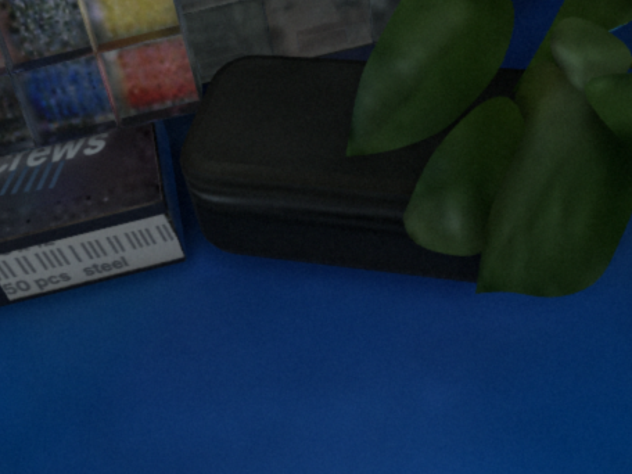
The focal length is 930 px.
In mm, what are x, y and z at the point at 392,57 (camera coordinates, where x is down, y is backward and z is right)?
(-77, -401, 33)

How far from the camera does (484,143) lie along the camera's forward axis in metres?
0.365

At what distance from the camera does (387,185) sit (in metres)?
0.438

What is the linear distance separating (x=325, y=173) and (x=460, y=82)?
0.084m

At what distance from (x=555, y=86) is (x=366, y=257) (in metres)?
0.162

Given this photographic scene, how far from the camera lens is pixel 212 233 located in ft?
1.628

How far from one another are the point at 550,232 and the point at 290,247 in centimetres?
17.0

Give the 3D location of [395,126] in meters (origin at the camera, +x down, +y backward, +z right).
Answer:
(-0.048, -0.408, 0.034)

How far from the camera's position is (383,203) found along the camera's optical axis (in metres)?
0.440

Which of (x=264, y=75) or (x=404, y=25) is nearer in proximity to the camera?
(x=404, y=25)

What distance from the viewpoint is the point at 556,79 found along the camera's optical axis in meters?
0.339

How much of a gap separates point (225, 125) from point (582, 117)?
0.661 ft

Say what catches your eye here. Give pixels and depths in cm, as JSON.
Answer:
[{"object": "green plant", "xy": [564, 218], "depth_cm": 33.9}]

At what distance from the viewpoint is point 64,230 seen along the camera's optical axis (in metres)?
0.475

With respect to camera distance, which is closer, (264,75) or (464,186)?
(464,186)

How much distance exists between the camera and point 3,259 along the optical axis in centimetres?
48.1

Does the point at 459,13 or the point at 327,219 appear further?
the point at 327,219

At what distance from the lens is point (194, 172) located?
0.463 meters
